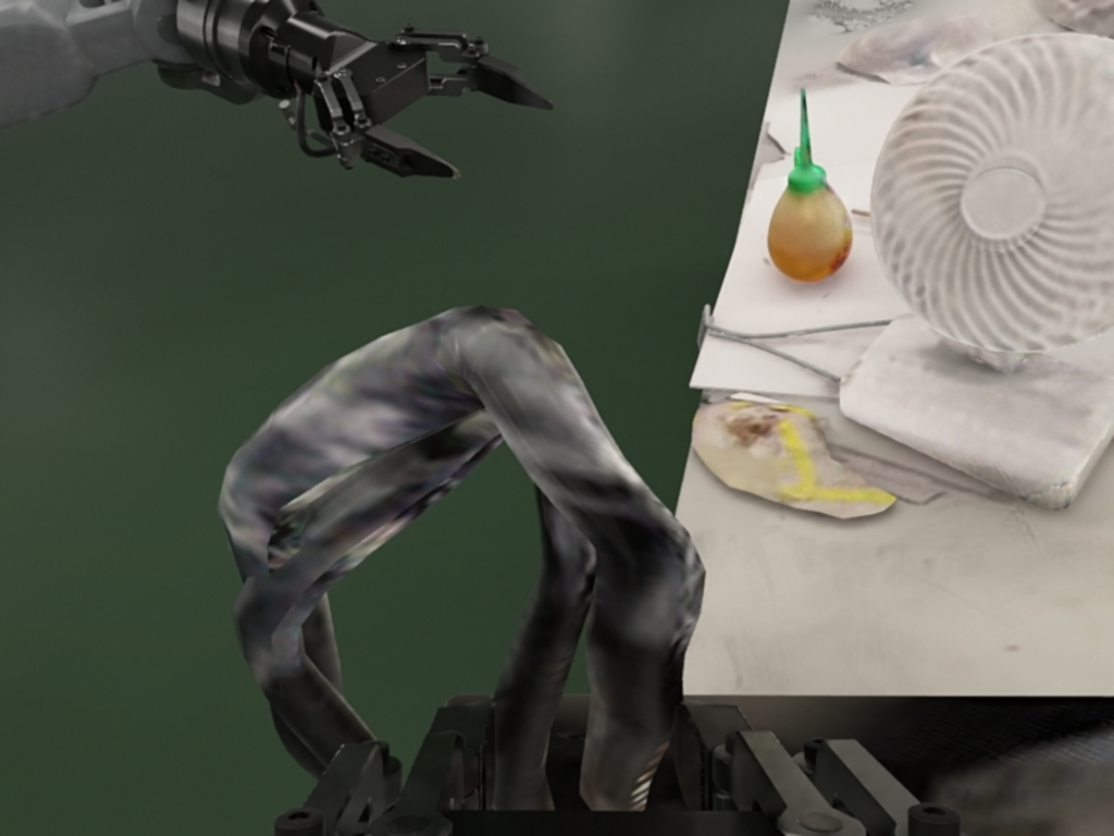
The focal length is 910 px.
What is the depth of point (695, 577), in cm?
17.9
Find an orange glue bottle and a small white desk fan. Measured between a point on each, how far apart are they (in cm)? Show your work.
Orange glue bottle: pixel (800, 229), depth ≈ 65.2 cm
Small white desk fan: pixel (952, 171), depth ≈ 48.1 cm
Offset across the image ≈ 3.5 cm
Depth offset = 65.2 − 48.1 = 17.1 cm
Straight-line distance = √(offset across the image² + depth offset²) = √(3.5² + 17.1²) = 17.5 cm
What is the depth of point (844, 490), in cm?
51.5
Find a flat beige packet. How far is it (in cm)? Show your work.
Location: (752, 462)
Edge pixels: (693, 423), (864, 479)
Size in the image = √((864 − 693)² + (479 − 423)²) = 180 px
Real size ≈ 11.4 cm
Distance from the camera = focal length × real size / size in the image = 910 × 11.4 / 180 = 57.6 cm
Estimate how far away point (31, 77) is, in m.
0.62
